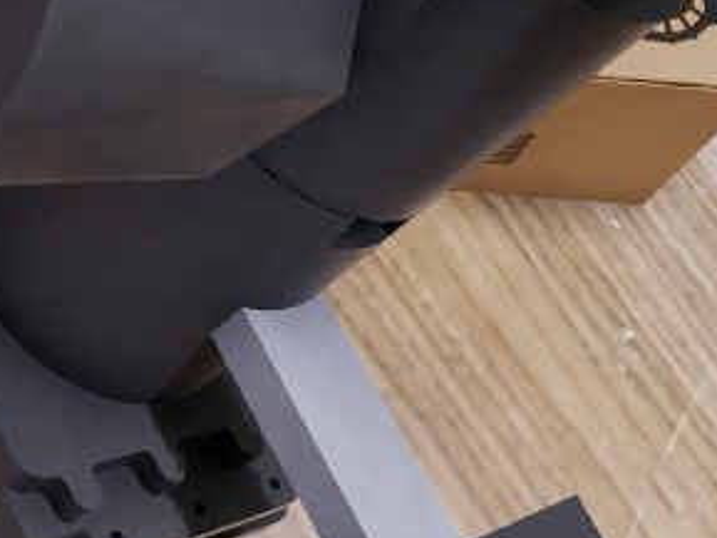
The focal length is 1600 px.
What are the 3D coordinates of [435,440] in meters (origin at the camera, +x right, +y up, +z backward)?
(0.019, -0.044, -0.413)

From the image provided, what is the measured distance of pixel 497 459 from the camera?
0.417m

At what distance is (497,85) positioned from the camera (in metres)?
0.210

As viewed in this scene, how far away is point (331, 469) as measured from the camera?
0.236m

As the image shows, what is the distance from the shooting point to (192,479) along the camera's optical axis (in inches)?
10.55

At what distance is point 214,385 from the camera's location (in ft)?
0.906

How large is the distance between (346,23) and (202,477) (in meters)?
0.115

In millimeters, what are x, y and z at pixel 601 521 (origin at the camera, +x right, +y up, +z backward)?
(62, -65, -419)

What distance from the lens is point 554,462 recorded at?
0.422 metres

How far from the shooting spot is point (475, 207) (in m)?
0.448

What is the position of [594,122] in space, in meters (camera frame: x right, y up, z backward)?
(0.059, 0.037, -0.418)

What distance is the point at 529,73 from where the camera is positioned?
0.210 m

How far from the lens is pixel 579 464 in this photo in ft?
1.391
